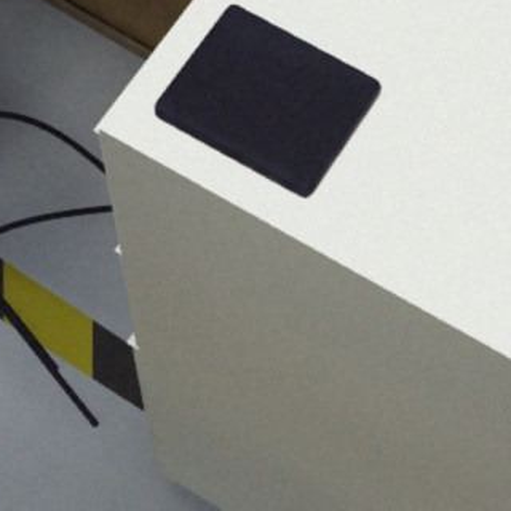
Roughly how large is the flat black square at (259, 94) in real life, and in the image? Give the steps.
Physical size ≈ 7.4 cm
Endpoints: (190, 56), (347, 143)
Size in the image = √((347 − 190)² + (143 − 56)²) = 179 px
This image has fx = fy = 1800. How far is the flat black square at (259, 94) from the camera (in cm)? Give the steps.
Distance from the camera = focal length × physical size / size in the image = 1800 × 7.4 / 179 = 74.4 cm
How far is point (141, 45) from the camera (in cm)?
125.9
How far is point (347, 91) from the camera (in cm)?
72.7
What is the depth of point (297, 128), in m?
0.718
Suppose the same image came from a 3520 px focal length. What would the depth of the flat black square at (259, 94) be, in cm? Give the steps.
Distance from the camera = focal length × physical size / size in the image = 3520 × 7.4 / 179 = 145.5 cm
